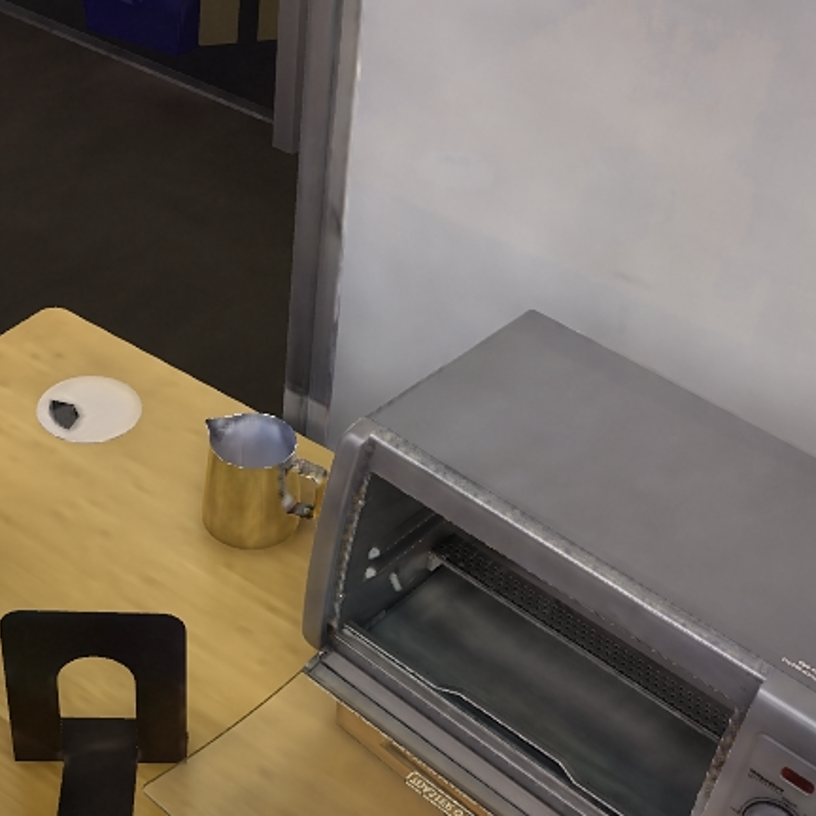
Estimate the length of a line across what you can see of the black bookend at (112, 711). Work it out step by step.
Real size ≈ 11.8 cm
Edges: (9, 714), (186, 710)
Size in the image = √((186 − 9)² + (714 − 710)²) = 177 px
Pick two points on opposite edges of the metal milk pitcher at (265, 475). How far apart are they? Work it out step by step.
Real size ≈ 10.7 cm
Edges: (265, 414), (265, 547)
Size in the image = 547 − 414 = 133 px
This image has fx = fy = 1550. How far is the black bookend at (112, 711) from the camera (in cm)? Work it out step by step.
Distance = focal length × real size ÷ size in the image = 1550 × 11.8 ÷ 177 = 103.3 cm
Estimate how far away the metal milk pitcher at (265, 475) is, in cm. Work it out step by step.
Distance = focal length × real size ÷ size in the image = 1550 × 10.7 ÷ 133 = 124.7 cm
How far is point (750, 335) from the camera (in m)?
1.275
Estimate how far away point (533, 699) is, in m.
1.051
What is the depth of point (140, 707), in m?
1.037
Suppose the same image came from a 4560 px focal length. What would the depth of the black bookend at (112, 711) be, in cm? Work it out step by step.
Distance = focal length × real size ÷ size in the image = 4560 × 11.8 ÷ 177 = 304.0 cm
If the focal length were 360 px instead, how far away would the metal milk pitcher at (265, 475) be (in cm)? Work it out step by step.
Distance = focal length × real size ÷ size in the image = 360 × 10.7 ÷ 133 = 29.0 cm
